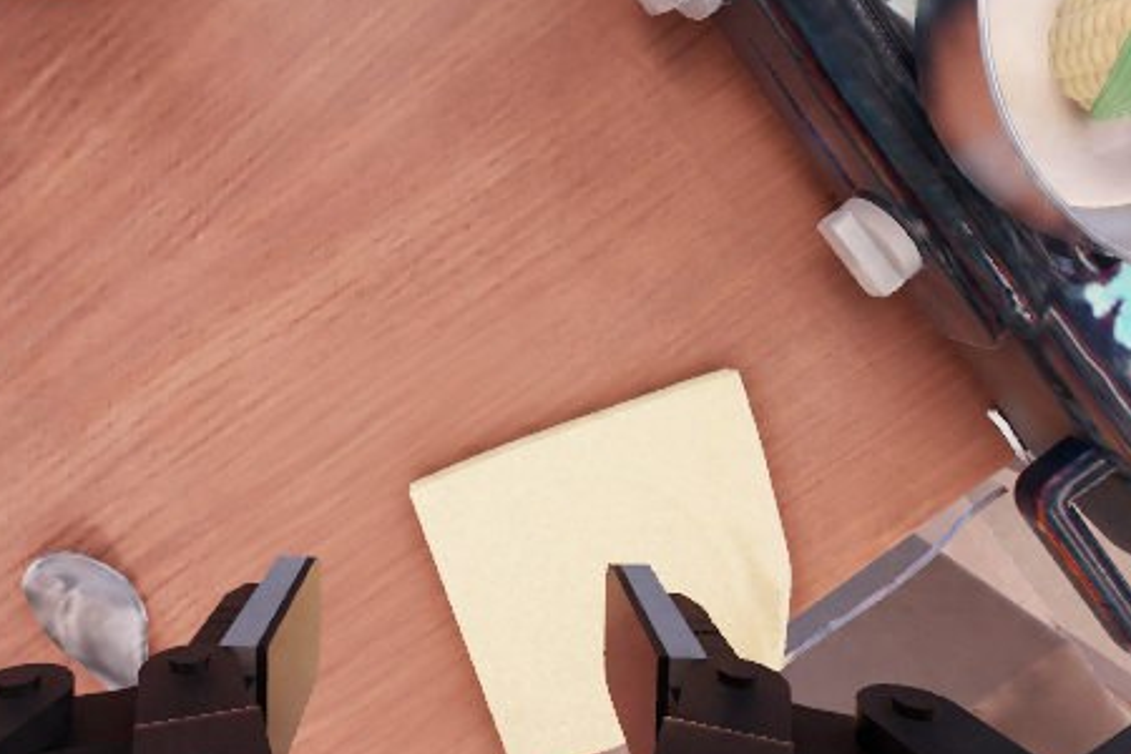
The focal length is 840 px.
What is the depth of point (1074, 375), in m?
0.216
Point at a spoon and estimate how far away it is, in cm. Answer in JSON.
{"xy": [81, 594], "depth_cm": 26.6}
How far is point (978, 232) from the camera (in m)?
0.212
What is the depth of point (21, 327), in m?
0.258
